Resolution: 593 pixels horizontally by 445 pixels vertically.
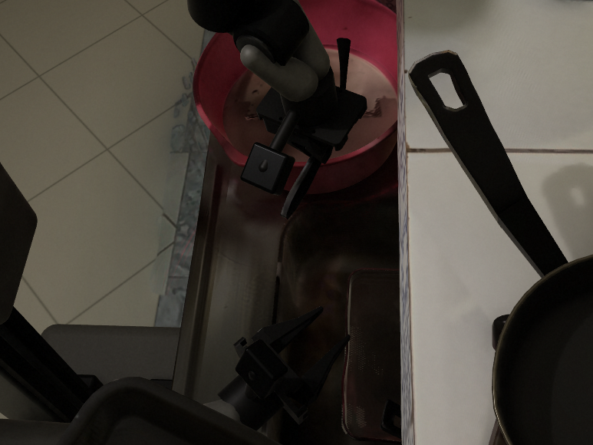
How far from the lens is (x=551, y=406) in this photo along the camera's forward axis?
0.427m

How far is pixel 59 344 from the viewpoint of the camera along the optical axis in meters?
1.618

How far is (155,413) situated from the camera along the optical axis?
0.467m

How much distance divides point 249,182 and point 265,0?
6.86 inches

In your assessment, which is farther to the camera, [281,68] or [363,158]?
[363,158]

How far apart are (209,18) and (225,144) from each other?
301 millimetres

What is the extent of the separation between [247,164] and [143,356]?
996mm

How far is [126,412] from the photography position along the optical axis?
1.555ft

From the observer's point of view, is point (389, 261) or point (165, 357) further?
point (165, 357)

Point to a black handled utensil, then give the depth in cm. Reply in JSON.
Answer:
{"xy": [311, 169], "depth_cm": 80.8}

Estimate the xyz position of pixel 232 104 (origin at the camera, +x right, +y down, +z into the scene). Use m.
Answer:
(-0.097, -0.178, 1.069)

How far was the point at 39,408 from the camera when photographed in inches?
49.86

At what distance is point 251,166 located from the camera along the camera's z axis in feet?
2.318

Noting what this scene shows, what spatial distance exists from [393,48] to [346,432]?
557mm

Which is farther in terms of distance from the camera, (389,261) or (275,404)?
(389,261)

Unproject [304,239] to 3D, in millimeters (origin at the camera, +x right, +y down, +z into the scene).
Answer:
(13, 26, 1086)

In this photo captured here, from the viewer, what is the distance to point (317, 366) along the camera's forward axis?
0.738 m

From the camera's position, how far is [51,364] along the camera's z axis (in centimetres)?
129.6
